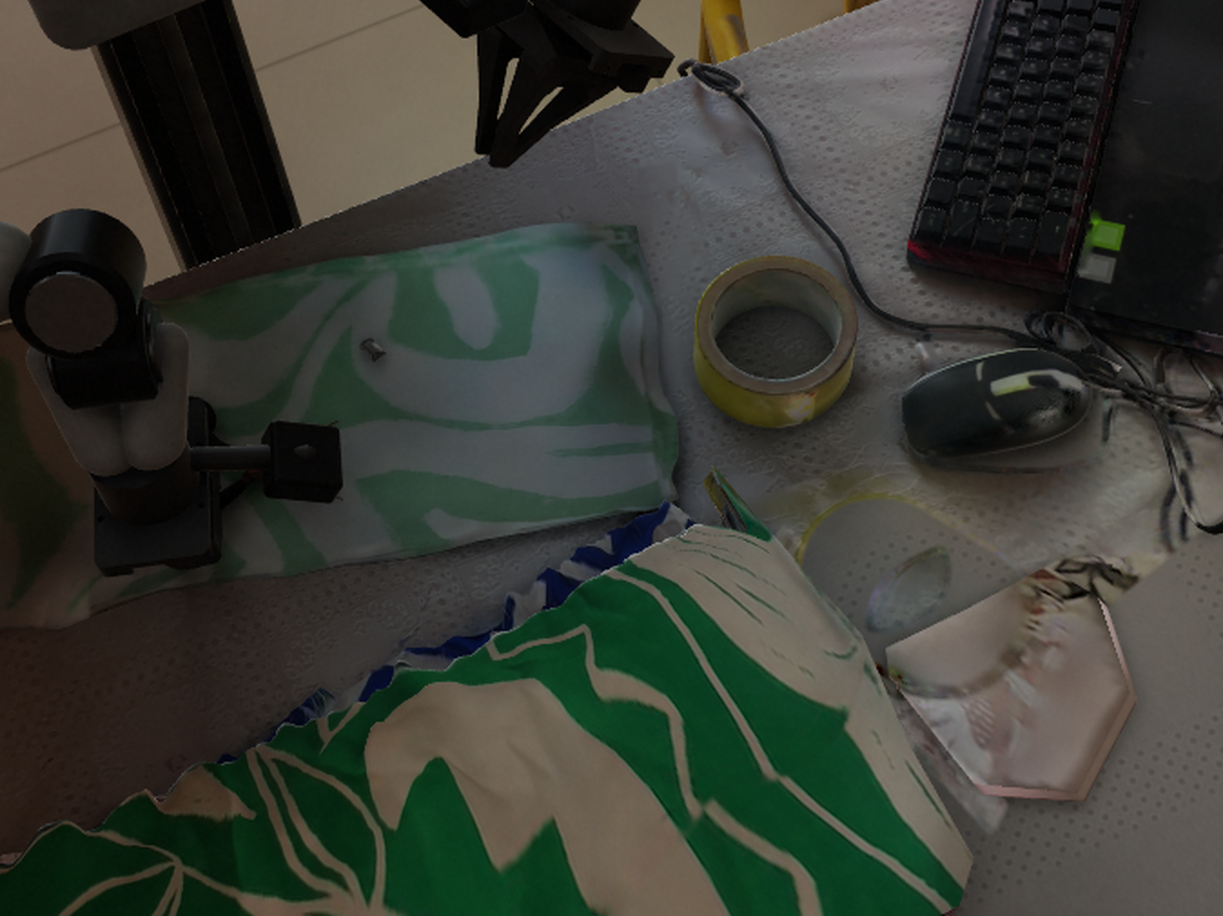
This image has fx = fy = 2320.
**Question:** narrower than 0.03 m, the black computer mouse at (997, 401)? Answer in JSON.
**Answer:** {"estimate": false}

**Question:** narrower than 0.2 m, the yellow tape roll? Answer in JSON.
**Answer:** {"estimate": true}

**Question:** Can u tell how long the black computer mouse at (997, 401) is
(Unit: m) Answer in JSON.
**Answer:** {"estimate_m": 0.12}

